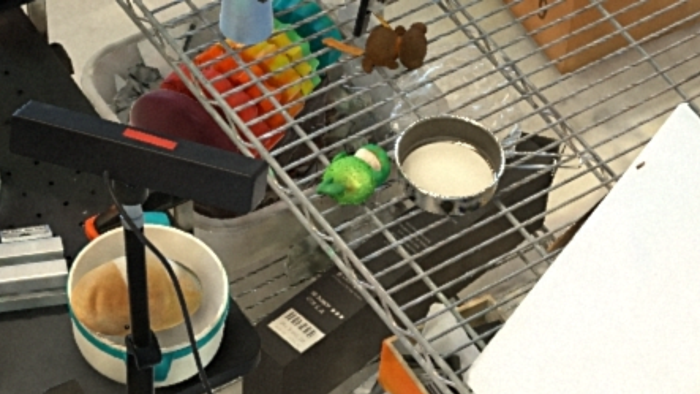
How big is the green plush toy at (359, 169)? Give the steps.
True span: about 6.3 cm
Edge pixels: (332, 199), (380, 147)
Span in the image = sqrt((380 - 332)^2 + (199 - 147)^2) = 71 px
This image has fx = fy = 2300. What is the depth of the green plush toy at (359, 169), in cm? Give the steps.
Depth = focal length * true span / span in the image = 2300 * 6.3 / 71 = 204.1 cm
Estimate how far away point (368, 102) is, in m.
2.820
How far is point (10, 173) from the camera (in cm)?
192.5
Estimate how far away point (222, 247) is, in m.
2.632
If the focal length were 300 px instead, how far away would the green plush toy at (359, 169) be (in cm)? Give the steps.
Depth = focal length * true span / span in the image = 300 * 6.3 / 71 = 26.6 cm
